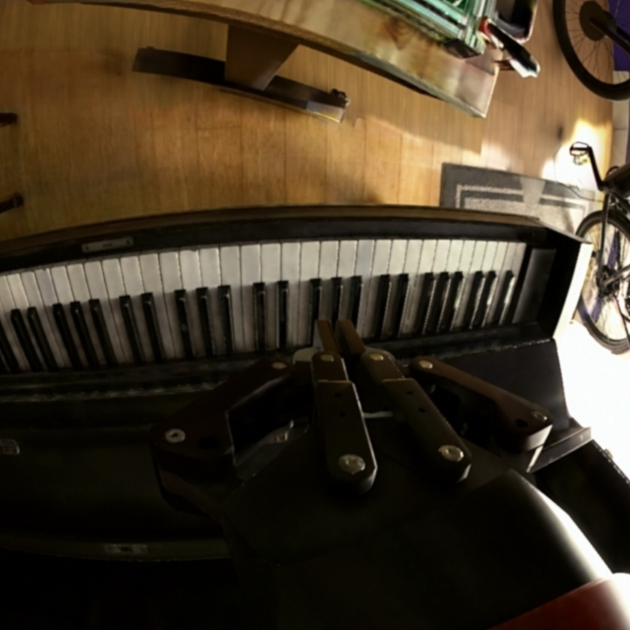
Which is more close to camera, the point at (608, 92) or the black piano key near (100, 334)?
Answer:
the black piano key near (100, 334)
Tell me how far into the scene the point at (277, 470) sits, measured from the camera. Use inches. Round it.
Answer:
~3 in
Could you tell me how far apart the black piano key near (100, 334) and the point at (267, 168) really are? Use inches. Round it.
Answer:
~33 in
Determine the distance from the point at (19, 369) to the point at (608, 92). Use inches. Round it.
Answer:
~78 in
